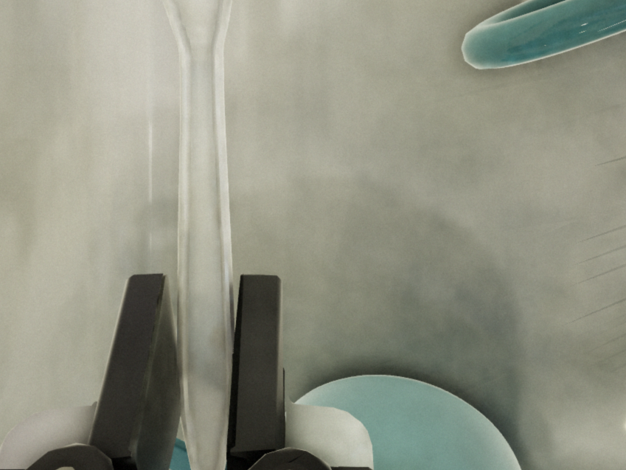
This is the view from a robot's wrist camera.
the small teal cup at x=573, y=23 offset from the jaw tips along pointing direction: 0.9 cm.
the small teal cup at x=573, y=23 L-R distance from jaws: 5.5 cm right.
